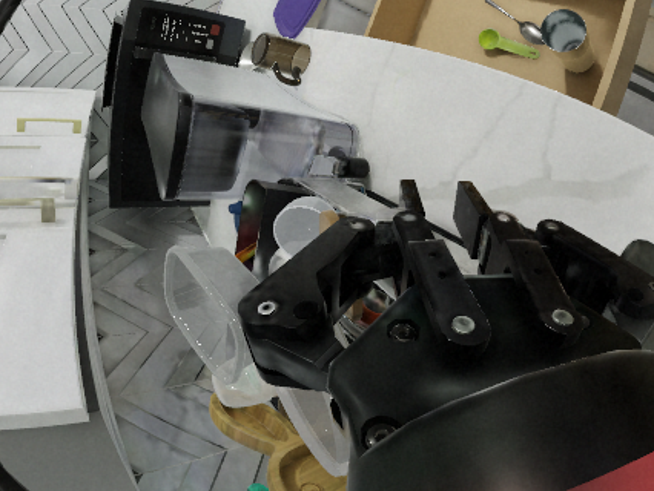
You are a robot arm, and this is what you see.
Q: Give me the difference in range between the surface at (x=492, y=131) and the surface at (x=333, y=258), the first being farther.
A: 219mm
Q: Which object lies further away from the lens, the brown mug located at (x=280, y=56) or the plastic container located at (x=264, y=134)?
A: the brown mug
Q: Estimate the distance from the camera to the dispenser located at (x=166, y=109).
A: 366mm
Q: Give the depth of the surface at (x=43, y=405) relative to the camera.
A: 168mm
